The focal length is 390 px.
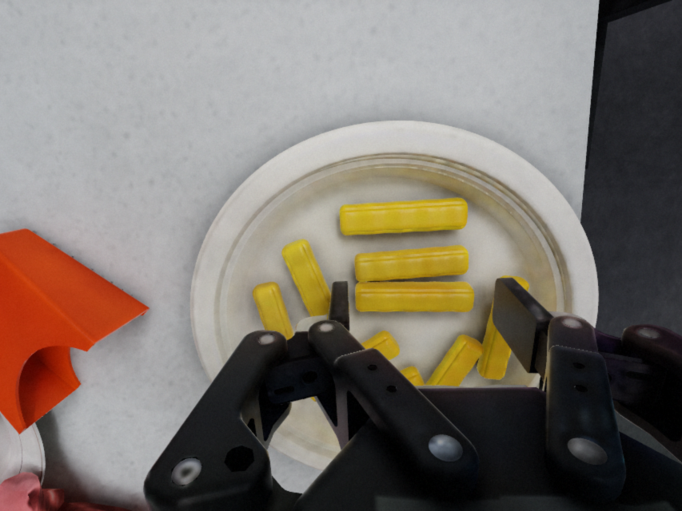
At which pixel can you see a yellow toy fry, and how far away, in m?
[316, 287], 0.174 m

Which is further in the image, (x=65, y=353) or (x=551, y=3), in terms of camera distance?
(x=65, y=353)

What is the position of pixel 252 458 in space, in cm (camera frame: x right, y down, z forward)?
(-1.8, 4.2, 7.9)

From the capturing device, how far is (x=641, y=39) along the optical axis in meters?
0.918

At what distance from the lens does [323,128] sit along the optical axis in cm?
16.3

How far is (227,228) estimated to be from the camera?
157mm

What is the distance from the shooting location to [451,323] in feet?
0.624

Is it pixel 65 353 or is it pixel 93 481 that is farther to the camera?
pixel 93 481

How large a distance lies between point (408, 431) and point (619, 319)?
1357 millimetres

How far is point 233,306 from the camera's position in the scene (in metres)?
0.178

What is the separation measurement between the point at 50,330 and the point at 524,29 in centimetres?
22.4

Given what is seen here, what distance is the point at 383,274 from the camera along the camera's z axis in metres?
0.171

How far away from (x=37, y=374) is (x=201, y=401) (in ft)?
0.547

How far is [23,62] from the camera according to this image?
0.156 metres

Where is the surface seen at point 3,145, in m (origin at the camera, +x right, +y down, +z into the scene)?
(-0.150, -0.049, 0.167)

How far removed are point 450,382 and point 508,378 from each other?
3.0 cm

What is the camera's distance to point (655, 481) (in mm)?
73
